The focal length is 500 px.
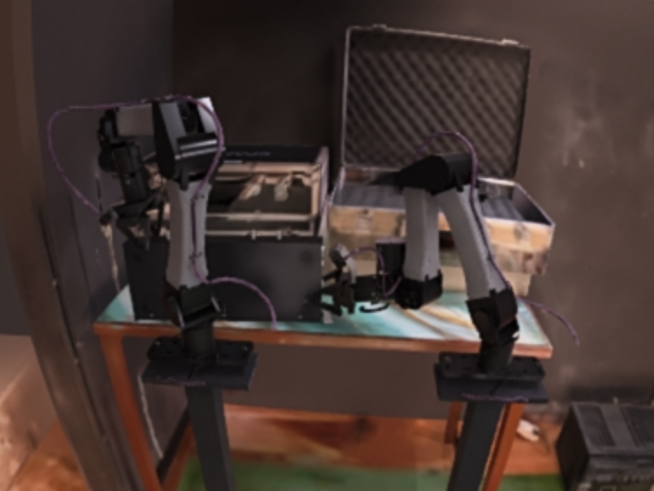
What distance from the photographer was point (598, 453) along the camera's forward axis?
137.9 cm

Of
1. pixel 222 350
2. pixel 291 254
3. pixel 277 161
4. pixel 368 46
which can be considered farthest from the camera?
pixel 368 46

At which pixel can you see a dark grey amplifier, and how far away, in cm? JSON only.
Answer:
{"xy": [626, 472], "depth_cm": 138.0}

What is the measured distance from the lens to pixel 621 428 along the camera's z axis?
147.9 cm

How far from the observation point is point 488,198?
1422 millimetres

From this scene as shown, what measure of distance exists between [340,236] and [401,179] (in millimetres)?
279

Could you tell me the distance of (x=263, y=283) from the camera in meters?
1.031

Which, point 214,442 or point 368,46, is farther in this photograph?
point 368,46

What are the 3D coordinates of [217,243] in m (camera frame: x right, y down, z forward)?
(-0.219, -0.007, 1.000)

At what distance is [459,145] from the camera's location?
145.4 cm

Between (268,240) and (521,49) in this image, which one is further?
(521,49)

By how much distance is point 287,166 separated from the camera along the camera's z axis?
4.104 ft

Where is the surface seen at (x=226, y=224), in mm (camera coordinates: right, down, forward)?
(-265, -59, 1319)

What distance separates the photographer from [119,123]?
2.814ft

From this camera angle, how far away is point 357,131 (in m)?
1.467

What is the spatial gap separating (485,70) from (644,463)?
1.384m

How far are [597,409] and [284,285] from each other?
130.7cm

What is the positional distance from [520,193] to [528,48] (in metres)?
0.431
